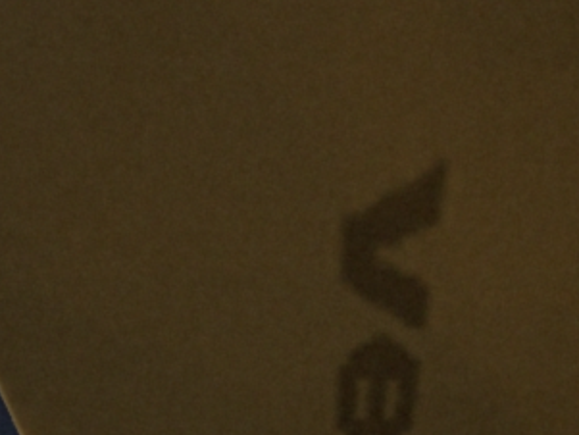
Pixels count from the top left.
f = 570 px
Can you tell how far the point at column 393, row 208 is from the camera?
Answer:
0.023 meters
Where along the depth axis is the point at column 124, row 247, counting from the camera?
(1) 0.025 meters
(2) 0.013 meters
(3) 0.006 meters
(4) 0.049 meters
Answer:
1
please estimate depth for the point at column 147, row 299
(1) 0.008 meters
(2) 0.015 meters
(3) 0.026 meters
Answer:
3
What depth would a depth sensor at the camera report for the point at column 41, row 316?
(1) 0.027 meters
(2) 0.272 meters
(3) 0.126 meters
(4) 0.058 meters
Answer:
1
